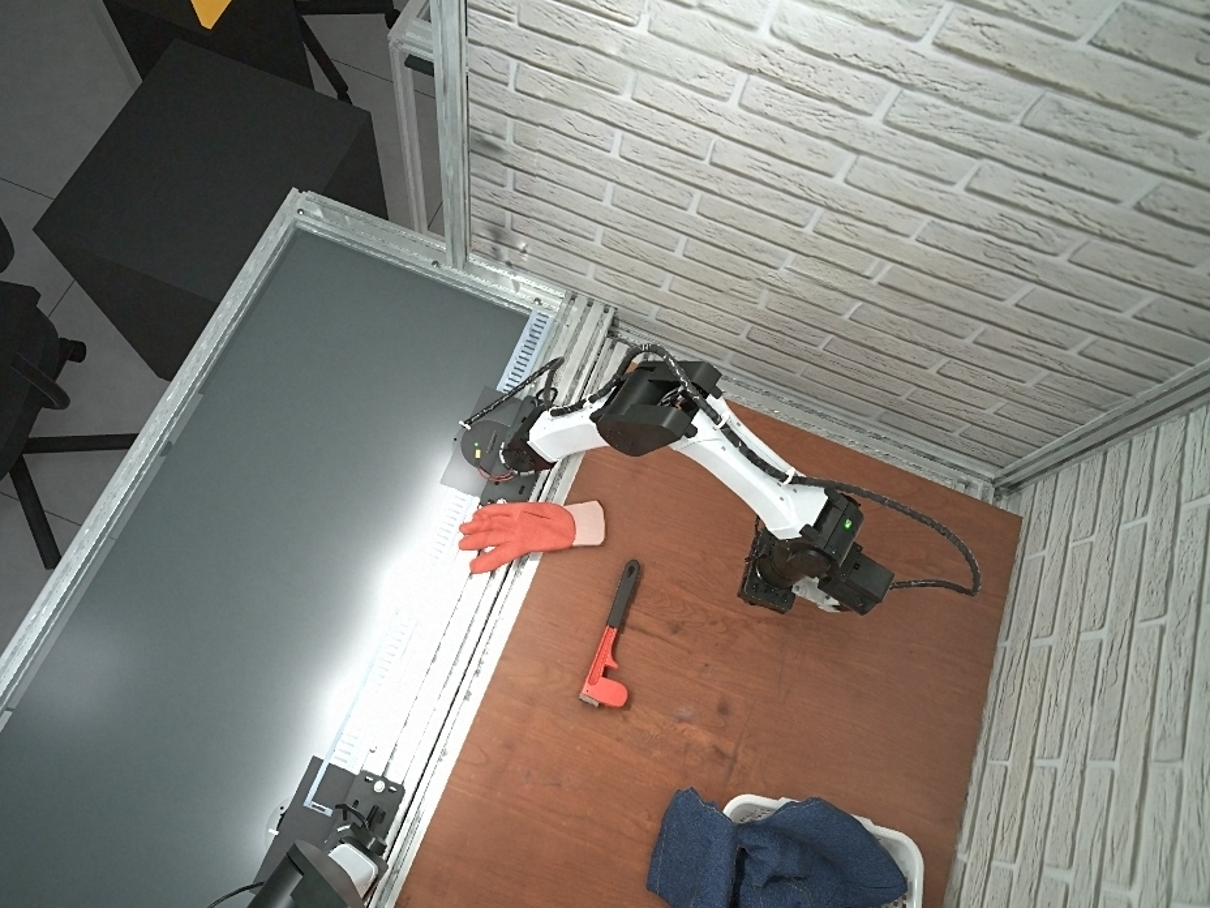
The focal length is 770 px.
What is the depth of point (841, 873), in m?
0.993
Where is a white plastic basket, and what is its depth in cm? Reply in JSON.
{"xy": [892, 844], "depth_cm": 100.8}
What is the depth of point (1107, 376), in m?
1.038
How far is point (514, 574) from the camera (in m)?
1.186
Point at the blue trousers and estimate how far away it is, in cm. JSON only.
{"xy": [746, 900], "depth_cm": 95.2}
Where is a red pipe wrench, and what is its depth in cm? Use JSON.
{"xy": [616, 694], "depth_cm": 110.0}
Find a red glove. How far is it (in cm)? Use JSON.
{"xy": [574, 526], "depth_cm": 118.4}
